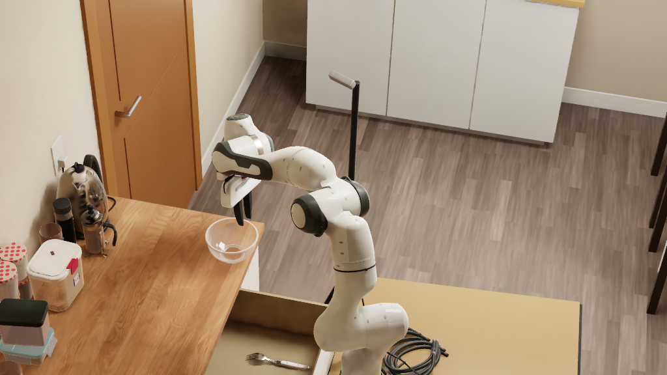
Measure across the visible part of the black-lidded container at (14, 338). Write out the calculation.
Actual size ≈ 12.9 cm
Edge pixels: (2, 340), (50, 328)
Size in the image = √((50 − 2)² + (340 − 328)²) = 49 px
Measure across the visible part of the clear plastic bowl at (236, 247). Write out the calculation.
Actual size ≈ 15.9 cm
Edge pixels: (209, 250), (255, 227)
Size in the image = √((255 − 209)² + (250 − 227)²) = 51 px
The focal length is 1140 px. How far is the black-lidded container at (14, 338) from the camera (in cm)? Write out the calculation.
Depth = focal length × actual size / size in the image = 1140 × 12.9 / 49 = 300.1 cm
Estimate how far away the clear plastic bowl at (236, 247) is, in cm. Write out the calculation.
Depth = focal length × actual size / size in the image = 1140 × 15.9 / 51 = 355.4 cm
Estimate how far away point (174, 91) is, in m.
4.529
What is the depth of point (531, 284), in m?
4.721
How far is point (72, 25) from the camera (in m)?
3.466
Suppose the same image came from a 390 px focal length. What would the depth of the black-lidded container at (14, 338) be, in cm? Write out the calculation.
Depth = focal length × actual size / size in the image = 390 × 12.9 / 49 = 102.7 cm
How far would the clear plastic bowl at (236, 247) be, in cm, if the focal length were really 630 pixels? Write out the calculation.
Depth = focal length × actual size / size in the image = 630 × 15.9 / 51 = 196.4 cm
